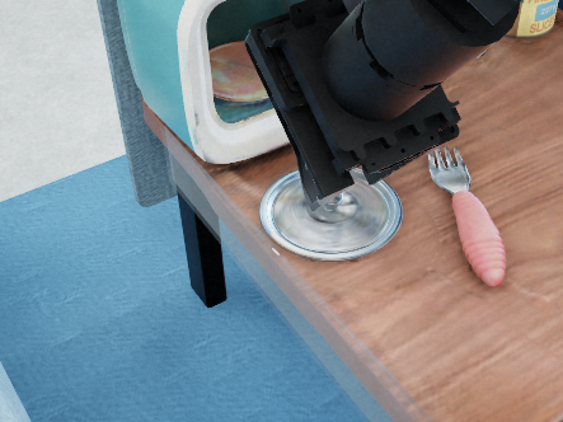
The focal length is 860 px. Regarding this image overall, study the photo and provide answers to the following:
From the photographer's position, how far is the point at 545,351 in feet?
1.611

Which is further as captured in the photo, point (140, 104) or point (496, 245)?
point (140, 104)

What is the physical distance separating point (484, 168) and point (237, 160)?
0.177 m

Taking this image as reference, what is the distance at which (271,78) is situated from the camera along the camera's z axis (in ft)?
1.543

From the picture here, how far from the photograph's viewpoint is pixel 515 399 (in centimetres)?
46.7

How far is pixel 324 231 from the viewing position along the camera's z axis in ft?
1.850

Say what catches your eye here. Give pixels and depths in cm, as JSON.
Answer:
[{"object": "fork", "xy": [486, 243], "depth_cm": 53.5}]

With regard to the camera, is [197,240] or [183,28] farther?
[197,240]

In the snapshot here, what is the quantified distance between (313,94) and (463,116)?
0.241 meters

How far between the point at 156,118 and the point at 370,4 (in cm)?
30.5

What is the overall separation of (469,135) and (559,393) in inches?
9.27

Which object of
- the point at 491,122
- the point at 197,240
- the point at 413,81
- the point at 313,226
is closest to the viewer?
the point at 413,81

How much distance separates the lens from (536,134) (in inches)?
25.31

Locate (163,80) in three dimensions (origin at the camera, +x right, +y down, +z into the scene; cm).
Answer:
(-7.9, -8.8, 58.7)

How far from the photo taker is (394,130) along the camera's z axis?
1.526 feet

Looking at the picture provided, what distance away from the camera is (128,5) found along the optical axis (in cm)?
58.5

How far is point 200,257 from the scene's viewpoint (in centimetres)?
76.7

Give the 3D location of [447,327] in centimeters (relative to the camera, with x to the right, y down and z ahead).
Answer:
(9.9, 6.9, 50.7)
